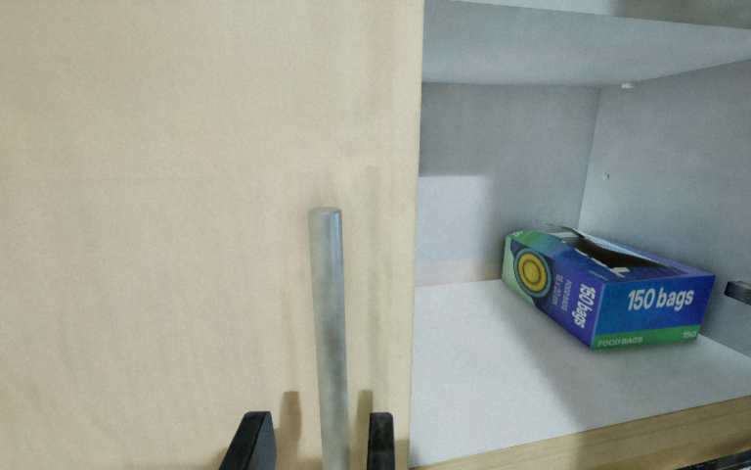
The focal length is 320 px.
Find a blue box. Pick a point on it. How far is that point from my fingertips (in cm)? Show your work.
Where the fingertips would meet: pixel (322, 432), depth ≈ 9.7 cm
Blue box: pixel (602, 294), depth ≈ 32.1 cm
Ahead = object depth − fingertip depth = 32.1 − 9.7 = 22.4 cm
Right of the fingertips ≈ 24.9 cm
Down from the fingertips ≈ 0.0 cm
Total distance = √(ahead² + right² + down²) = √(22.4² + 24.9² + 0.0²) = 33.5 cm
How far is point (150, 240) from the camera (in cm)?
12.6
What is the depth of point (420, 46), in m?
0.13
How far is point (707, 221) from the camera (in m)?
0.35
